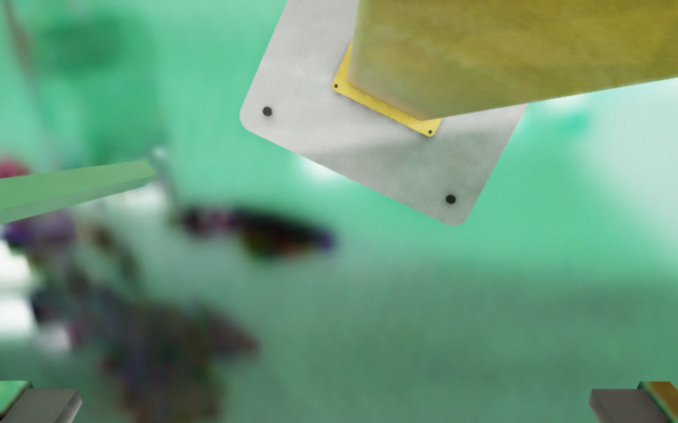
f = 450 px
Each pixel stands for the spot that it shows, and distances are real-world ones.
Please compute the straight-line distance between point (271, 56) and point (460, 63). roughly 513 mm
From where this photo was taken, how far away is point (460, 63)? roughly 319 mm
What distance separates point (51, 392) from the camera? roughly 66 mm
